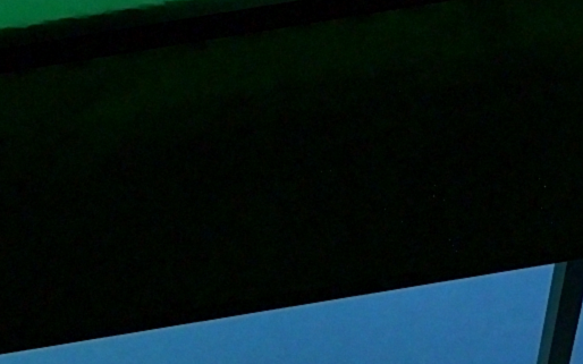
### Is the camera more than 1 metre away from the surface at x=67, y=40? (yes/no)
yes

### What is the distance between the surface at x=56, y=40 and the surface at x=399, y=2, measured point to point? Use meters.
The segment joining the surface at x=56, y=40 and the surface at x=399, y=2 has a length of 0.61 metres.

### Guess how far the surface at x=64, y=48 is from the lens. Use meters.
Measured from the camera, the surface at x=64, y=48 is 2.09 metres away.

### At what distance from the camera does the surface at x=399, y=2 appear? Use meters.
As far as I can tell, the surface at x=399, y=2 is 2.13 metres from the camera.

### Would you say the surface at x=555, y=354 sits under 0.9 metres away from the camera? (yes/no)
no

